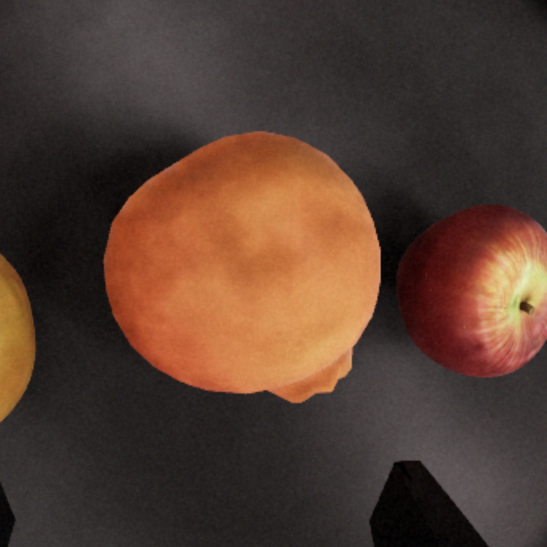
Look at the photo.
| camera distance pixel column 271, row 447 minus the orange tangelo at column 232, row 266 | 0.10 m |
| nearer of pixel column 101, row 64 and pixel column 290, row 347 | pixel column 290, row 347 |
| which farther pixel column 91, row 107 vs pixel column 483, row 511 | pixel column 483, row 511 |
